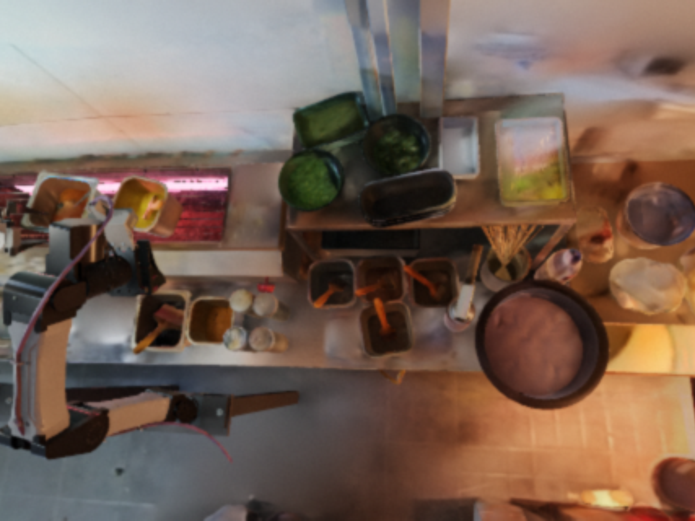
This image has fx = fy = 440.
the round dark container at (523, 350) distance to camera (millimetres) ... 1105
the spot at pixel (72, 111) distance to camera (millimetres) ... 1119
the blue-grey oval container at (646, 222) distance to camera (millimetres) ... 1193
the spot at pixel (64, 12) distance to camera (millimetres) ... 804
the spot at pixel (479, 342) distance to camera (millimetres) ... 1046
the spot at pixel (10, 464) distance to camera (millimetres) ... 2160
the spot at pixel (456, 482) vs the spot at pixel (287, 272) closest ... spot at pixel (287, 272)
